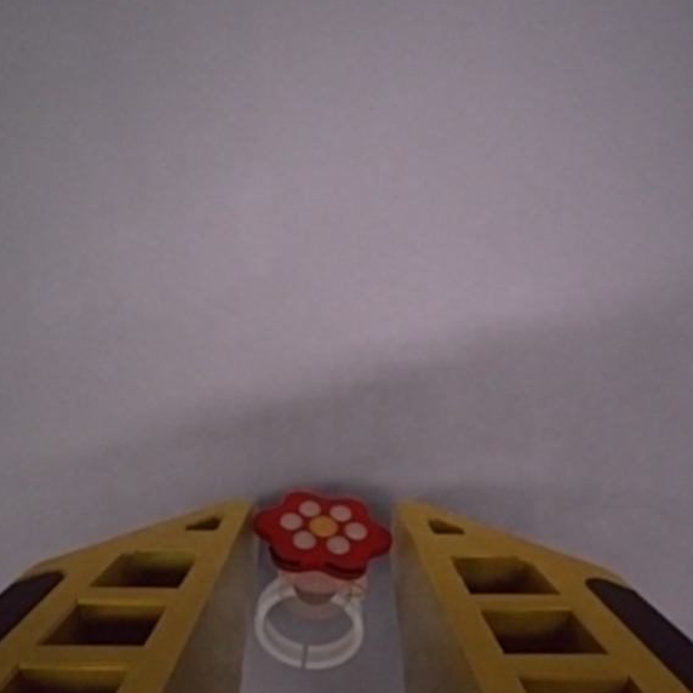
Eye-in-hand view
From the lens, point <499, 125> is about 10.4 cm away.
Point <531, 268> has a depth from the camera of 10.9 cm.
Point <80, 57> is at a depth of 10.0 cm.
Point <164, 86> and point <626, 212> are 9.6 cm apart.
